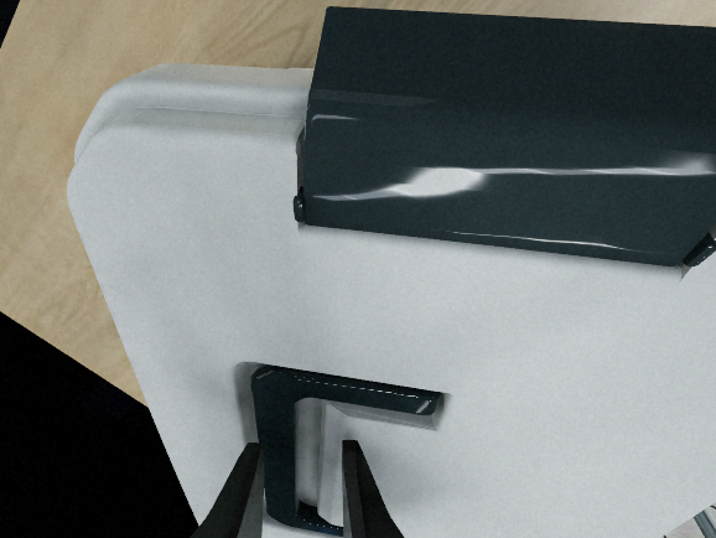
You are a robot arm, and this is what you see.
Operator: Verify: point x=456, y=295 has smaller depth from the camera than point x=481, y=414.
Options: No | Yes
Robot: Yes
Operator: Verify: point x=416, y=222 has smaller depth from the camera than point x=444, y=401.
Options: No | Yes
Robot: Yes
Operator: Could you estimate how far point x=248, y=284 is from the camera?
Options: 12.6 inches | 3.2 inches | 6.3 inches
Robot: 3.2 inches
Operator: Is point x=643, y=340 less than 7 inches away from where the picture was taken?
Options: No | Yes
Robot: Yes
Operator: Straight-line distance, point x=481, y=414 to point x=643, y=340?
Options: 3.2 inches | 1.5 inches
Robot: 1.5 inches
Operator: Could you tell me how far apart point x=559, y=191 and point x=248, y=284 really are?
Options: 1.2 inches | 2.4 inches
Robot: 2.4 inches
